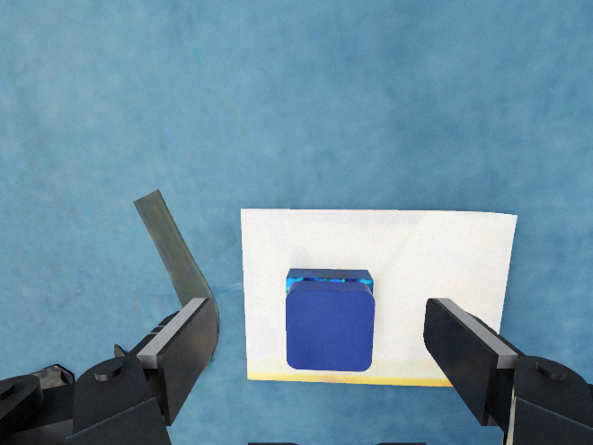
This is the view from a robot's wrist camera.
(1) how wide is the blue box at (342, 314), more than 3 centimetres?
Solution: yes
